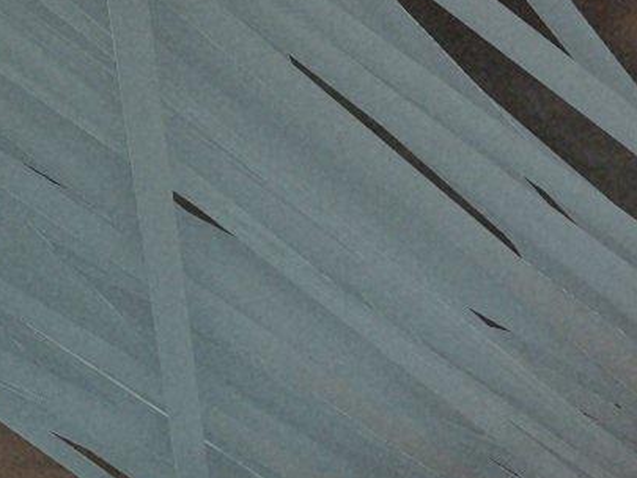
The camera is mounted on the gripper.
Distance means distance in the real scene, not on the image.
| Euclidean distance the point at (507, 439) to the point at (282, 231) | 0.03 metres |
| Euclidean distance the point at (299, 211) to the point at (246, 99) | 0.01 metres |
| Euclidean distance the point at (82, 66) to the point at (453, 428) | 0.05 metres |
| viewer distance to the point at (82, 66) | 0.10 metres |
